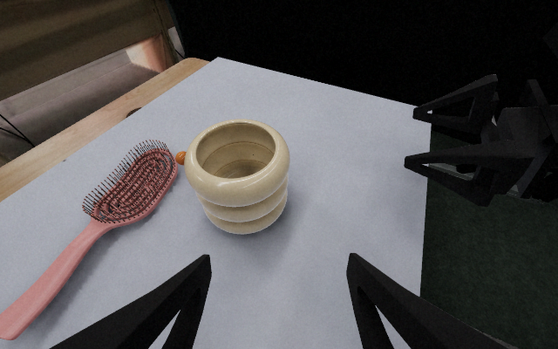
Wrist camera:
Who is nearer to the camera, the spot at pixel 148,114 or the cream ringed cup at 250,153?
the cream ringed cup at 250,153
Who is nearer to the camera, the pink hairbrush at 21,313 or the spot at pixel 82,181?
the pink hairbrush at 21,313
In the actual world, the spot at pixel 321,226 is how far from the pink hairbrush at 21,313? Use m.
approx. 0.284 metres
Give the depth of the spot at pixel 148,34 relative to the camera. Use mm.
approx. 1427 millimetres
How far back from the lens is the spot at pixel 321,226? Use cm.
approx. 25.9 centimetres
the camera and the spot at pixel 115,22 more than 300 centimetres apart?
no
